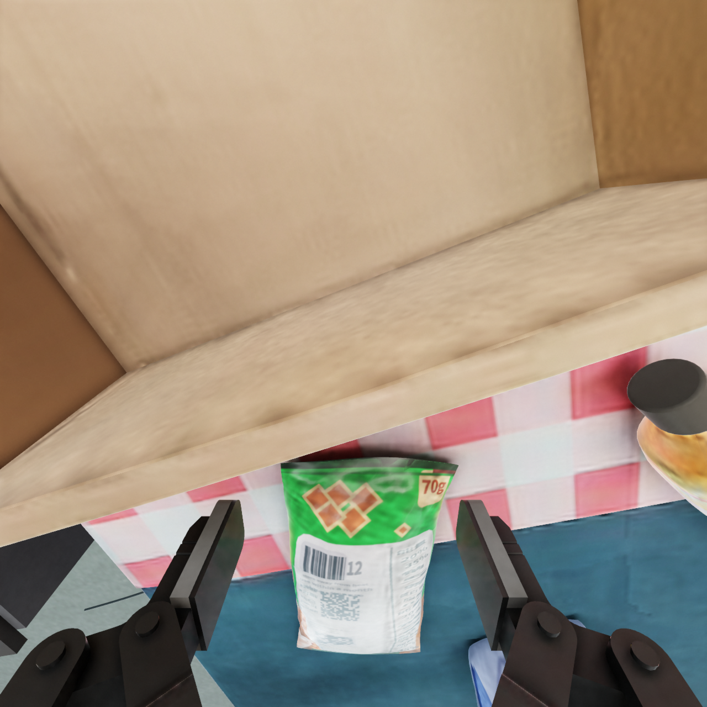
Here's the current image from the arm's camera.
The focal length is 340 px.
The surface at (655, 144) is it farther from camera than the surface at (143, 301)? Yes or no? No.
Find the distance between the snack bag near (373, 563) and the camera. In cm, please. 20.1
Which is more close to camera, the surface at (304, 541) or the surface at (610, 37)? surface at (610, 37)
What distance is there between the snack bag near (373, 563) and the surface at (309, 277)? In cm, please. 16.6
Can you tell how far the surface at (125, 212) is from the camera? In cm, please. 15.4
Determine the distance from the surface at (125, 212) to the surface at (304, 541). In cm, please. 19.6
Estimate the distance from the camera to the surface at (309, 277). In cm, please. 16.4
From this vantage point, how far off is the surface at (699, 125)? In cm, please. 10.3
